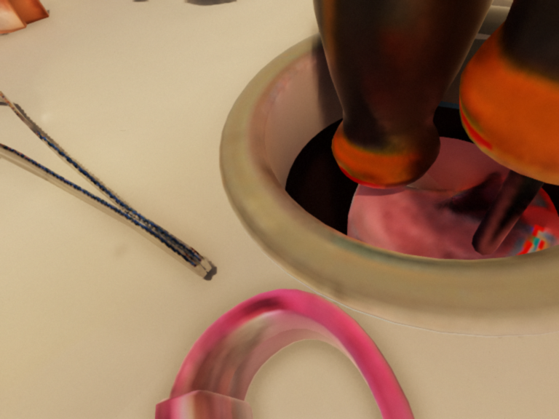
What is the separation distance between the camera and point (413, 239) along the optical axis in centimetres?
7.6

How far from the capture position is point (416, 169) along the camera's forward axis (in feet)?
0.250

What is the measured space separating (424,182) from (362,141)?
0.071ft

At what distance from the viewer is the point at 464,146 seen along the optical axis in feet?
0.303

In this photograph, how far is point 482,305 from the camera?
0.037 m

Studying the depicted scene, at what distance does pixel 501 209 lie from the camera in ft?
0.198

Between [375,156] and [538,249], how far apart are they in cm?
4.1

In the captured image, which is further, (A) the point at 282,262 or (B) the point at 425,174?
(B) the point at 425,174

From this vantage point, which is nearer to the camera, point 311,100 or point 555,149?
point 555,149

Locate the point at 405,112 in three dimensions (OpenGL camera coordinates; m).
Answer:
(0.024, 0.018, -0.063)

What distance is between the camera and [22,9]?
0.127m

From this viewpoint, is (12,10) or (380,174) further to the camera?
(12,10)

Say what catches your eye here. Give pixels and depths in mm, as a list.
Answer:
- pink grooming accessory (263,326): 31 mm

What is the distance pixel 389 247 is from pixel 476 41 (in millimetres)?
49

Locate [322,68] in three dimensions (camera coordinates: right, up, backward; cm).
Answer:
(1.0, 3.3, -7.8)

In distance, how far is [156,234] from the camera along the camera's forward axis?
4.6cm

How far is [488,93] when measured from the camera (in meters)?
0.040

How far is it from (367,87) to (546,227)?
0.177 feet
